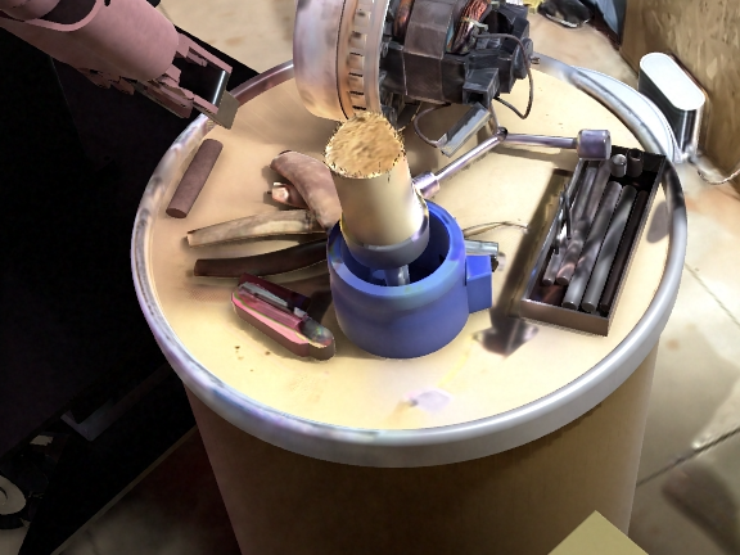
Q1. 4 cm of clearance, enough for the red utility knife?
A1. yep

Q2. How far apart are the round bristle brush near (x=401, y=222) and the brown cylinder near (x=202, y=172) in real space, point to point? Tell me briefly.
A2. Roughly 22.2 cm in a straight line.

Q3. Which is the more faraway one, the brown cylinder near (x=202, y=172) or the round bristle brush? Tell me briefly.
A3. the brown cylinder

